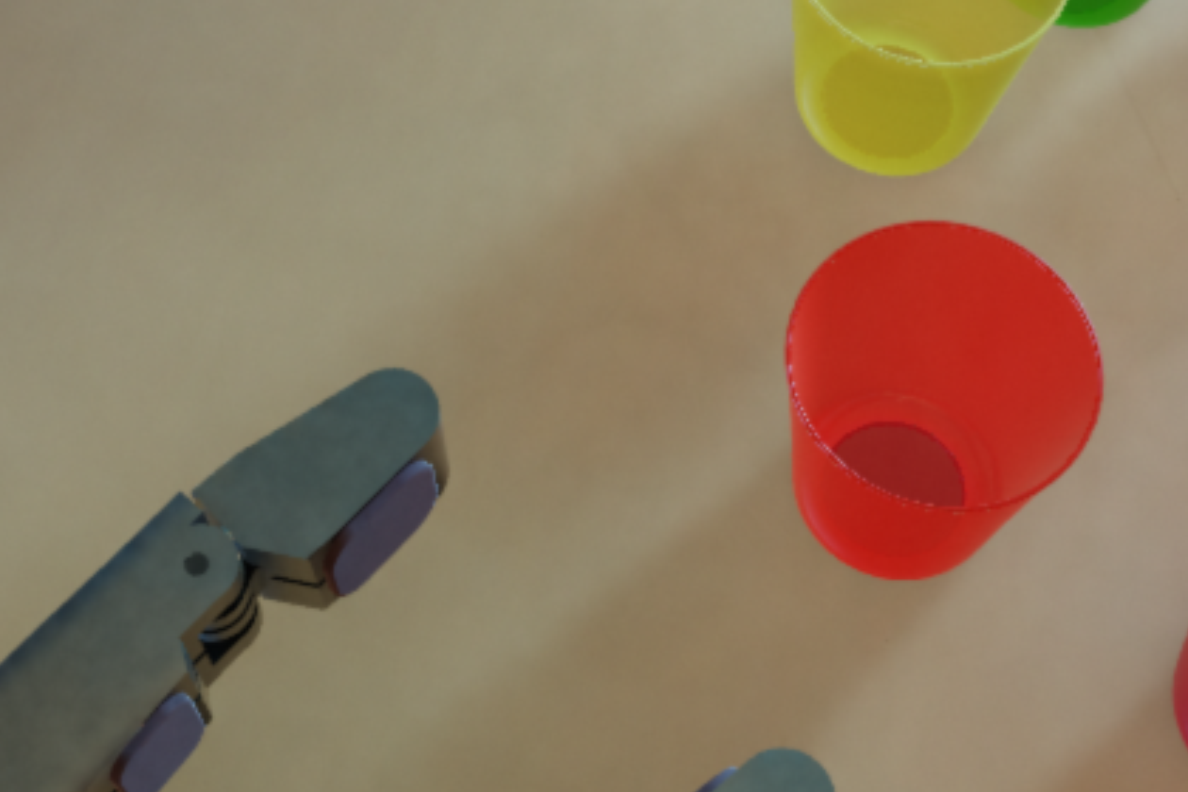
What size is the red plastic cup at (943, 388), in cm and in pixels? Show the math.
Real size ≈ 9.4 cm
Edge pixels: (943, 220), (943, 574)
Size in the image = 574 − 220 = 354 px
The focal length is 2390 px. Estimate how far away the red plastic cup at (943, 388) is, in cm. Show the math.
Depth = focal length × real size ÷ size in the image = 2390 × 9.4 ÷ 354 = 63.5 cm
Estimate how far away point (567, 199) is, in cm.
69.7
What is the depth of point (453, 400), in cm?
66.4
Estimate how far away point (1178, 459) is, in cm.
66.9
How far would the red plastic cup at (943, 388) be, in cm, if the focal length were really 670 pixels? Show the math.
Depth = focal length × real size ÷ size in the image = 670 × 9.4 ÷ 354 = 17.8 cm
